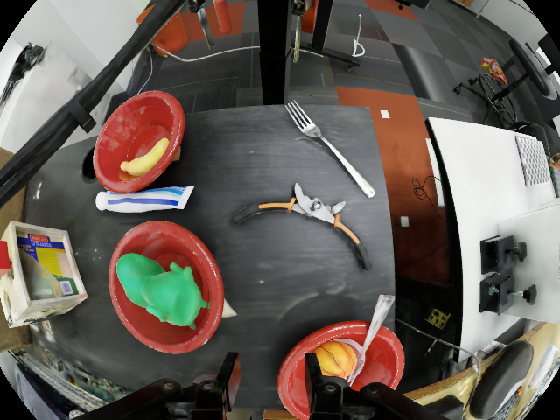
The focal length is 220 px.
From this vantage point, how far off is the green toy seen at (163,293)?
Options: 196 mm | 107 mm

196 mm

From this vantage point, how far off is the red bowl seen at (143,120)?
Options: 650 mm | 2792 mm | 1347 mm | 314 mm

314 mm

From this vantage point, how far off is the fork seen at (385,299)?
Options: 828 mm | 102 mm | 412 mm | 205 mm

205 mm

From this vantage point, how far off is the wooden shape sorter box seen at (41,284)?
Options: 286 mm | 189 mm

189 mm

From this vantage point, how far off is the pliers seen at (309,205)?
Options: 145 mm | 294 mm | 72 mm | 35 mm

294 mm

